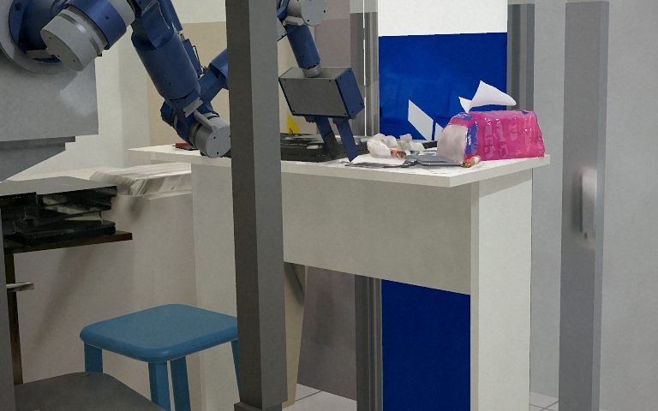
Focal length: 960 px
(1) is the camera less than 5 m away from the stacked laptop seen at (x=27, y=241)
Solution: Yep
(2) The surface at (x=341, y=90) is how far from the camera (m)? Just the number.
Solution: 1.72
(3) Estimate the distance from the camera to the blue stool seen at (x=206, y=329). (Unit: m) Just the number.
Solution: 2.03
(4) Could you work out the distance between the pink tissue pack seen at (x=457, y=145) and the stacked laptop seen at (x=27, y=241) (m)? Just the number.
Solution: 1.08
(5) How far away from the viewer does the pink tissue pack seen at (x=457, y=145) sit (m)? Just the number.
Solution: 1.83
